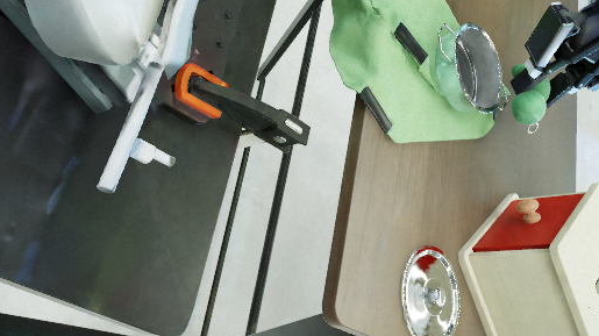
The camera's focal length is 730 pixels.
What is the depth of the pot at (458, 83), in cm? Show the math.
True span ≈ 8.8 cm
Edge pixels: (460, 28), (476, 110)
Span in the image = sqrt((476 - 460)^2 + (110 - 28)^2) = 84 px
Distance = focal length * true span / span in the image = 730 * 8.8 / 84 = 76.5 cm
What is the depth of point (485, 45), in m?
0.815
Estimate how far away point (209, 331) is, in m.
1.366
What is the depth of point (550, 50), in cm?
70.5
